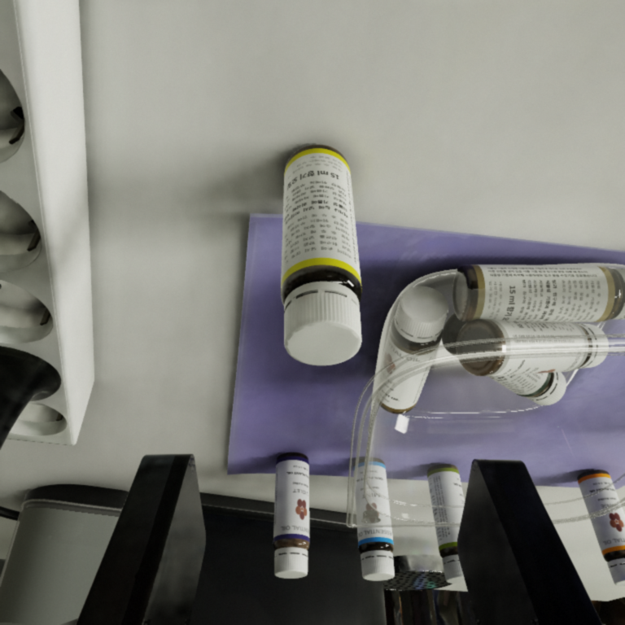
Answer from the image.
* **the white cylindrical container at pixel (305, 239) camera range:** 15.2 cm
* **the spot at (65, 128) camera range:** 15.3 cm
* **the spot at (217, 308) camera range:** 25.2 cm
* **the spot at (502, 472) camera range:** 7.6 cm
